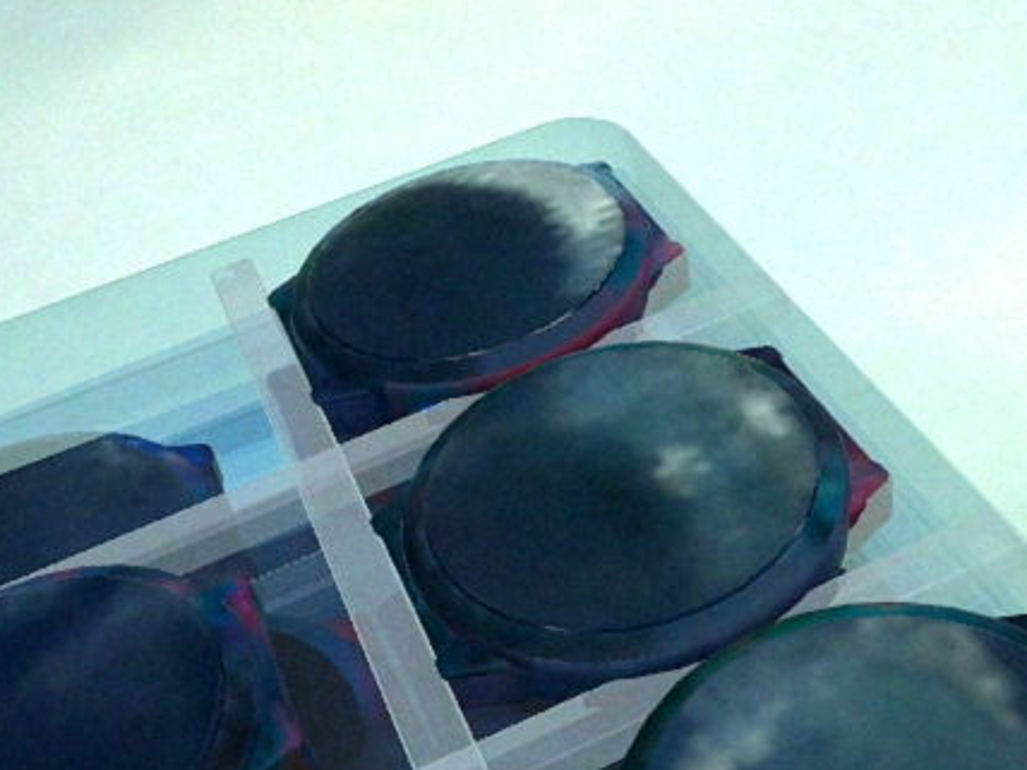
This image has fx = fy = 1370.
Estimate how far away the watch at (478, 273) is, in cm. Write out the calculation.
Physical size ~ 5.5 cm
Edges: (294, 352), (640, 204)
Size in pixels = sqrt((640 - 294)**2 + (352 - 204)**2) = 376 px
Depth = focal length * physical size / size in pixels = 1370 * 5.5 / 376 = 20.0 cm
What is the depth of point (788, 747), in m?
0.13
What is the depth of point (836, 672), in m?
0.14
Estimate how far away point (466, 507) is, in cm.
16.3
